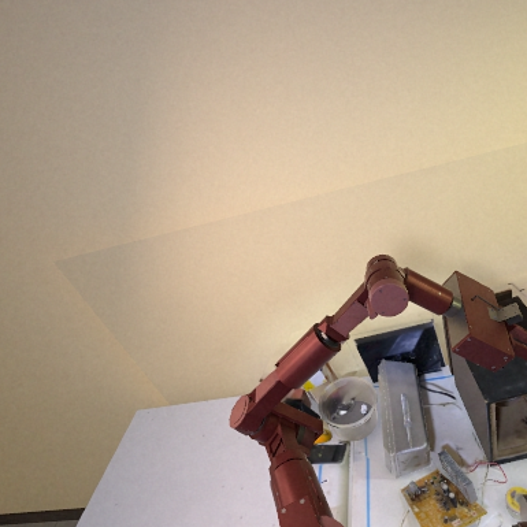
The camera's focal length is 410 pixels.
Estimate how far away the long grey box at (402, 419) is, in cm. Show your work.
True size ≈ 26.5 cm
Edge pixels: (395, 361), (409, 473)
Apparent size = √((409 - 395)² + (473 - 361)²) = 113 px
Depth = focal length × true size / apparent size = 410 × 26.5 / 113 = 96.2 cm
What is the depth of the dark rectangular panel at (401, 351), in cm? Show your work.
True size ≈ 20.3 cm
Edge pixels: (363, 361), (439, 343)
Apparent size = √((439 - 363)² + (361 - 343)²) = 78 px
Depth = focal length × true size / apparent size = 410 × 20.3 / 78 = 106.7 cm
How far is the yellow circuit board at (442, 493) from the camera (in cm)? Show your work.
True size ≈ 13.6 cm
Edge pixels: (412, 511), (469, 479)
Apparent size = √((469 - 412)² + (511 - 479)²) = 65 px
Depth = focal length × true size / apparent size = 410 × 13.6 / 65 = 85.8 cm
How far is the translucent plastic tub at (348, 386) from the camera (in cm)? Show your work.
True size ≈ 15.7 cm
Edge pixels: (347, 376), (347, 440)
Apparent size = 440 - 376 = 64 px
Depth = focal length × true size / apparent size = 410 × 15.7 / 64 = 100.6 cm
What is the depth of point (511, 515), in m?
0.80
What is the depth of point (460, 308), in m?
0.66
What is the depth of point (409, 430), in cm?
89.6
